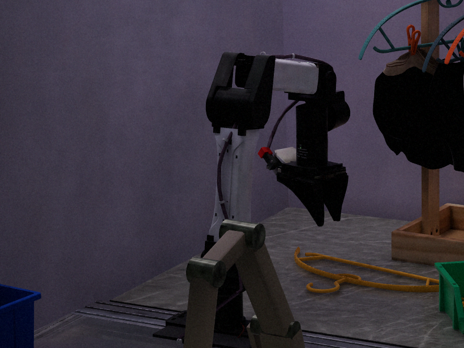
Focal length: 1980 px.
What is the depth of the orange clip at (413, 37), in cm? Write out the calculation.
Actual size ≈ 5.0 cm
Edges: (412, 25), (415, 51)
Apparent size = √((415 − 412)² + (51 − 25)²) = 26 px
Depth = focal length × actual size / apparent size = 1980 × 5.0 / 26 = 380.8 cm
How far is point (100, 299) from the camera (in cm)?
354.8
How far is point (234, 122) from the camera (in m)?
3.315
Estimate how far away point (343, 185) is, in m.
3.566
